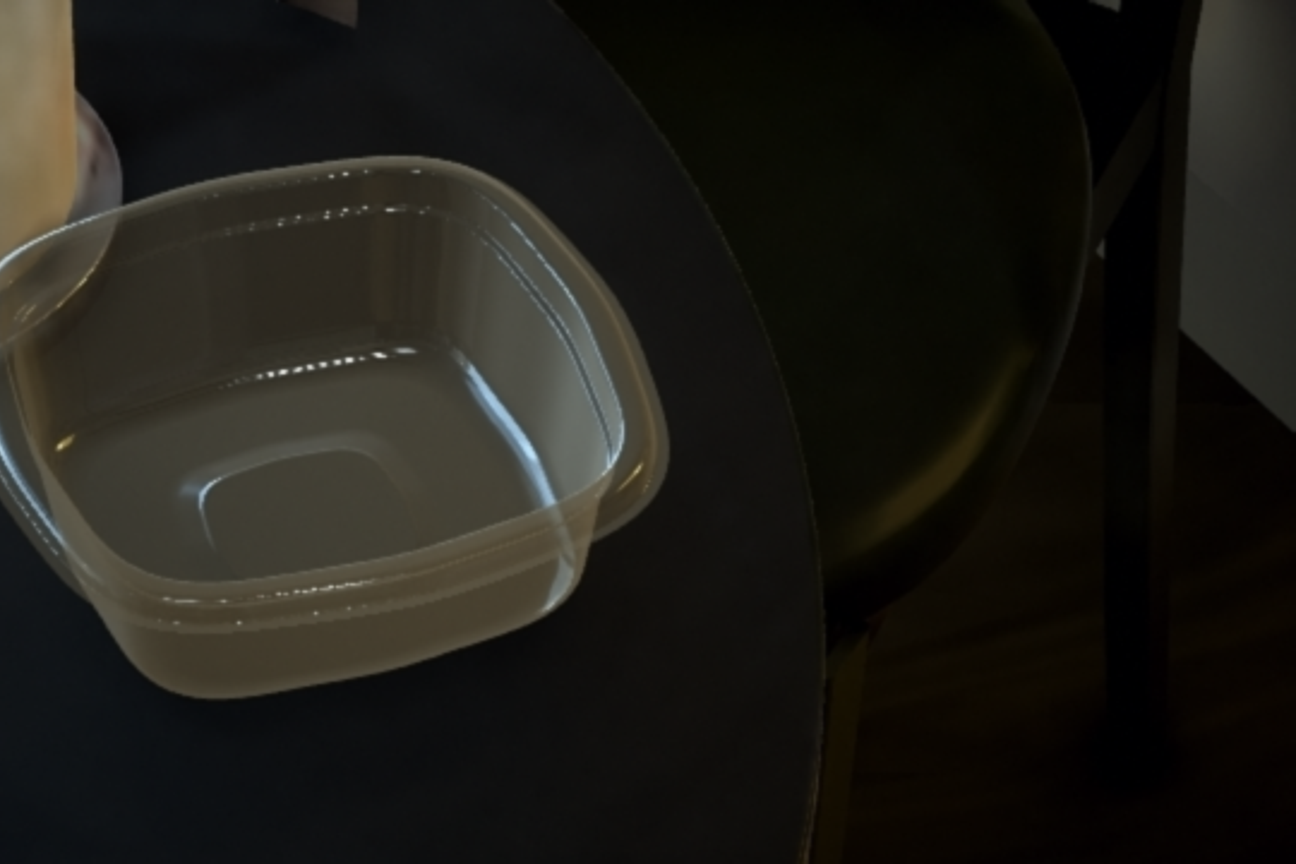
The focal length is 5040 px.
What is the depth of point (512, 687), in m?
1.33
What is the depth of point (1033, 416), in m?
1.90
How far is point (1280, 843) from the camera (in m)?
2.31
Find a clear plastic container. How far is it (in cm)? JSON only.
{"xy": [190, 402], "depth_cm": 141.5}
